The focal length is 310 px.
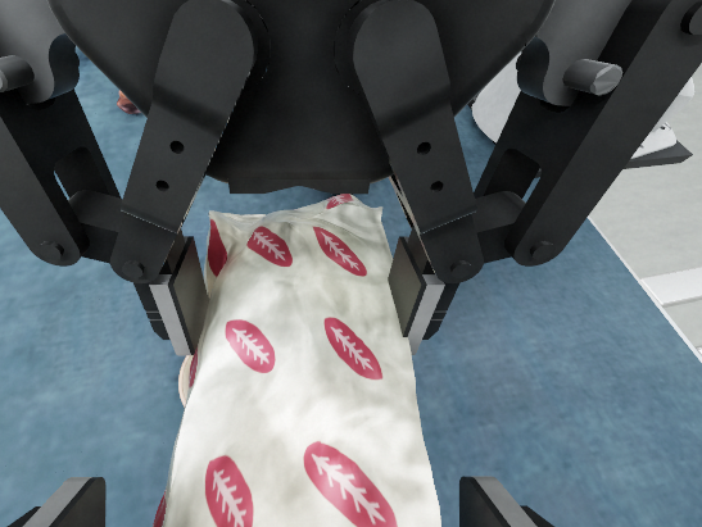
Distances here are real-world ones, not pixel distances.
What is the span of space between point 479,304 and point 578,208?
0.758 ft

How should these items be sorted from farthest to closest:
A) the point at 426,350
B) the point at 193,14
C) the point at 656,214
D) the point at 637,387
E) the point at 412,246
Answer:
the point at 656,214
the point at 637,387
the point at 426,350
the point at 412,246
the point at 193,14

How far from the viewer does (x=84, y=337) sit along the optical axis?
0.728ft

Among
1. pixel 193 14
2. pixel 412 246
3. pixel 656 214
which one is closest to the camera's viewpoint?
pixel 193 14

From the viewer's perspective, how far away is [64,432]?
197 mm

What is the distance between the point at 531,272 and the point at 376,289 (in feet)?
0.842

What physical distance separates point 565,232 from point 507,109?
0.349 m

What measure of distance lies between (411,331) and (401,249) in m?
0.026

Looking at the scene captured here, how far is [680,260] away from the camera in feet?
4.530

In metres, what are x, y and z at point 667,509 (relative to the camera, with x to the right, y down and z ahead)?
(0.192, 0.151, 0.261)

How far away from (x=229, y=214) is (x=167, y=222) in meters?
0.081

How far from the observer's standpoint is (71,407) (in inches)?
8.00

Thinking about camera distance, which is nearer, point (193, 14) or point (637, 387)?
point (193, 14)

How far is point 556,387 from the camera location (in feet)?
0.924

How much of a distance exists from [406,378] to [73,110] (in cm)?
11.4

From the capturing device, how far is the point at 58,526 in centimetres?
5.6

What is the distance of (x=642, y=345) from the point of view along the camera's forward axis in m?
0.311

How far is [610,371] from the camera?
296 mm

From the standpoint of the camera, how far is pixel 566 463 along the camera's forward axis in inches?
10.23

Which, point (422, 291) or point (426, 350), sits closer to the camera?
point (422, 291)

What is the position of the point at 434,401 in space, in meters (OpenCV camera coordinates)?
(0.055, 0.098, 0.258)

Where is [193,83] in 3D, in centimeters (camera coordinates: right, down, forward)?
(-2.4, -2.7, 4.1)

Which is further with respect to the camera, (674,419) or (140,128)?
(140,128)
